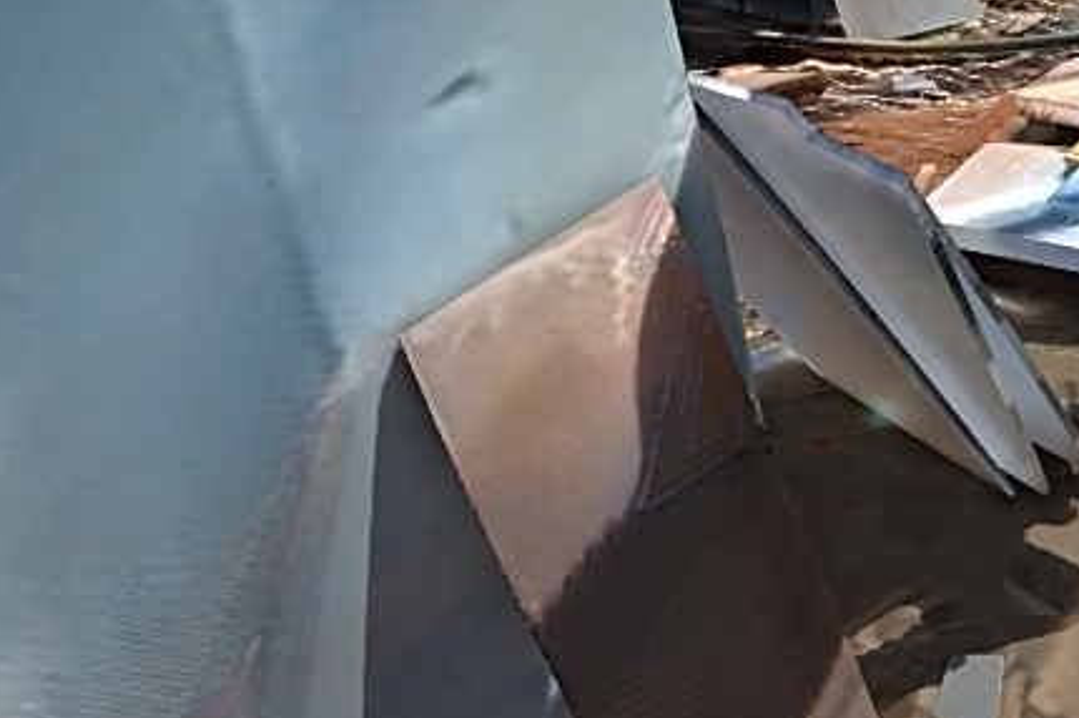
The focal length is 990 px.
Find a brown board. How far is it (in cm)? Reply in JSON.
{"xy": [631, 596], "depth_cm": 40.7}
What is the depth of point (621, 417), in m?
0.419
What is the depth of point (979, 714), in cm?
51.3
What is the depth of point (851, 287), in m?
0.560
